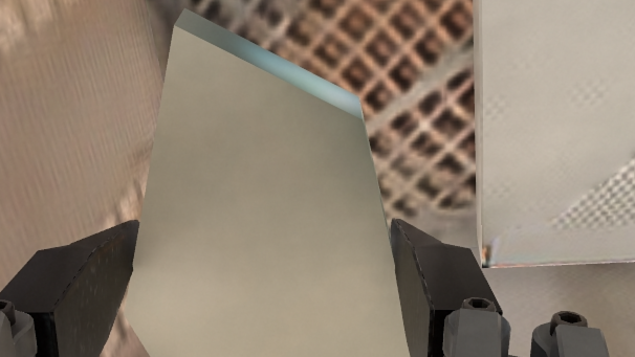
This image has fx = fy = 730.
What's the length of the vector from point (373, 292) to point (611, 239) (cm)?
Somewhere around 12.9 cm.
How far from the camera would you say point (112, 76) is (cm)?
It's about 23.8 cm away.
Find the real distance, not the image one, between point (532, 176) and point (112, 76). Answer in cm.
About 14.7 cm apart.
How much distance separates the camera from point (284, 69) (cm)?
Somewhere near 15.4 cm.
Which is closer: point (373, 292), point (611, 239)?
point (373, 292)
